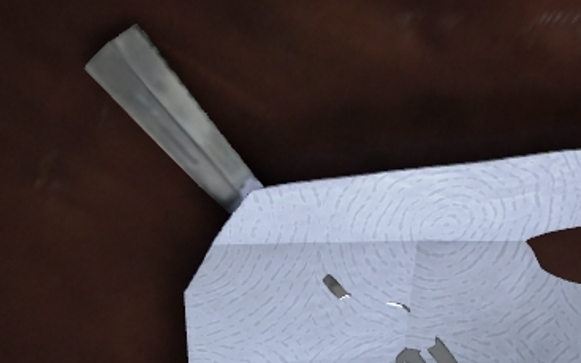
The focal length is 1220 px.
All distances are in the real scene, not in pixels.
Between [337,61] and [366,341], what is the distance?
0.087 meters

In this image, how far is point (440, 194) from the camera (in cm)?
34.1

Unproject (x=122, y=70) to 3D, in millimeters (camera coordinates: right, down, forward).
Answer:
(-45, -30, 327)

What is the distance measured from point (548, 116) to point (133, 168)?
0.385ft

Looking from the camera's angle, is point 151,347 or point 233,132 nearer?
point 233,132

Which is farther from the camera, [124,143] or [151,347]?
[151,347]

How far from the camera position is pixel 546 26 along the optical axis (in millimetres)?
332

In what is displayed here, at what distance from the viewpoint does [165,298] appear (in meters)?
0.358

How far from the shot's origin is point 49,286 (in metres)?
0.354

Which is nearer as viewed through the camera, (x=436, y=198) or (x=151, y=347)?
(x=436, y=198)

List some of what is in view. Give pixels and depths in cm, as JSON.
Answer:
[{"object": "silver cutlery handle", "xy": [121, 72], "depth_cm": 32.7}]

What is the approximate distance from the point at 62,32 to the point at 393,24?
0.088 meters

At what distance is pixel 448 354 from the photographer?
1.207ft

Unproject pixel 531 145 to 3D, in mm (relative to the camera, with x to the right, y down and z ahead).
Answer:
(68, -10, 346)

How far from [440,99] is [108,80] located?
91mm

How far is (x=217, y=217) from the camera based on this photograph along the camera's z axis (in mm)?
349

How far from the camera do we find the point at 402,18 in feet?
1.079

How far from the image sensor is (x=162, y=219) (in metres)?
0.348
